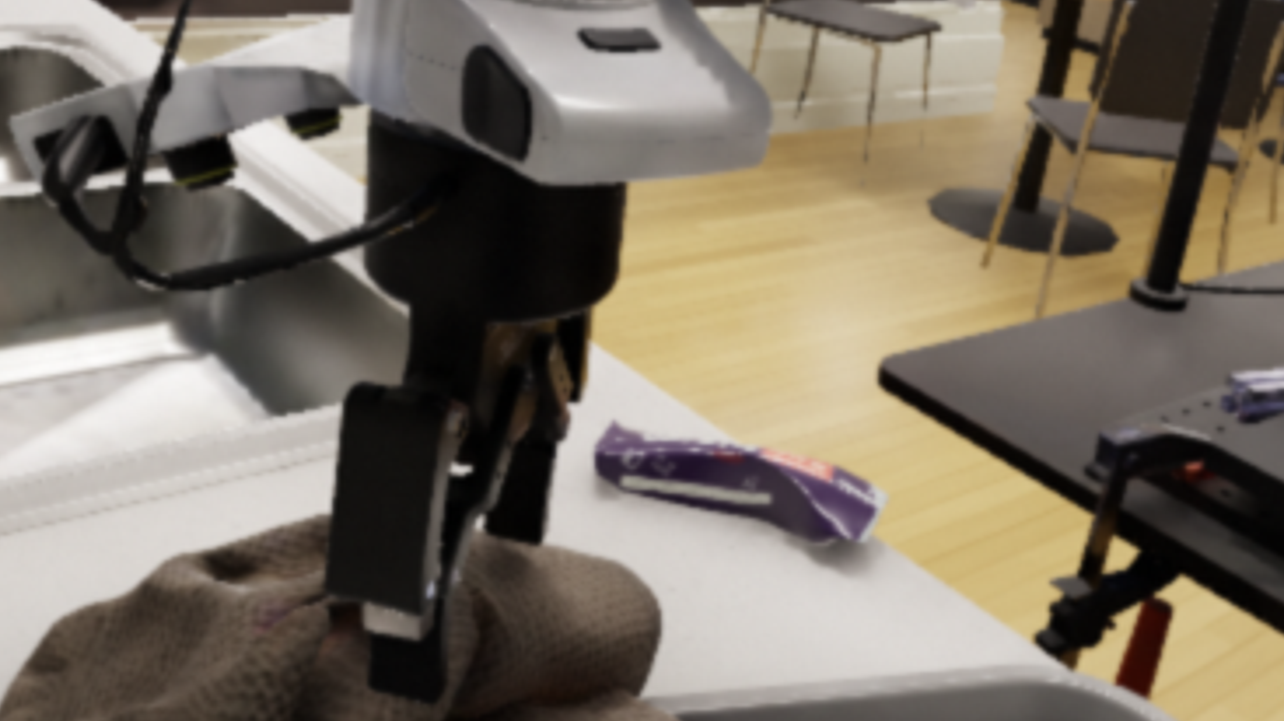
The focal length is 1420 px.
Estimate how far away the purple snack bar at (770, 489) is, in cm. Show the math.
Real size ≈ 13.9 cm
Opposite edges: (598, 442), (877, 518)
Size in pixels = √((877 - 598)² + (518 - 442)²) = 289 px
Depth = focal length · real size / size in pixels = 1420 · 13.9 / 289 = 68.3 cm
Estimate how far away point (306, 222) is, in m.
0.969
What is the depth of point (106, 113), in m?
0.349
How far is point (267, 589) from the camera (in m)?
0.463
